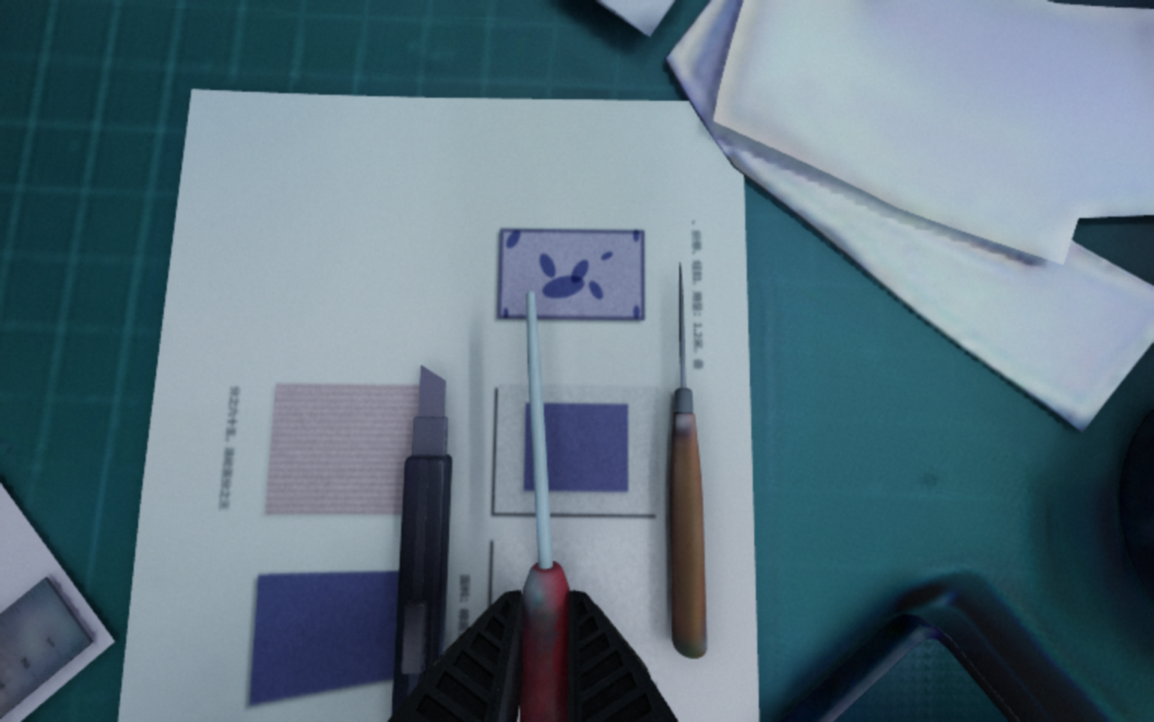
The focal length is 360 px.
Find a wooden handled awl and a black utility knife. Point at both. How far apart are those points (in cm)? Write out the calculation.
Wooden handled awl: pixel (690, 560), depth ≈ 11.4 cm
Black utility knife: pixel (425, 609), depth ≈ 11.4 cm
Difference across the image ≈ 8.6 cm
Depth difference = 11.4 - 11.4 = 0.0 cm
Straight-line distance = sqrt(difference across the image^2 + depth difference^2) = sqrt(8.6^2 + 0.0^2) = 8.6 cm
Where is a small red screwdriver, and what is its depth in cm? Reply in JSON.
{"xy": [553, 664], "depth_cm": 9.0}
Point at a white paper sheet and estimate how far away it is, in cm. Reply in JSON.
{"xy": [20, 563], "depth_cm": 12.4}
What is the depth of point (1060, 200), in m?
0.133
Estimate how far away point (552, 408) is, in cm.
12.9
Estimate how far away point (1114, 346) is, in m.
0.132
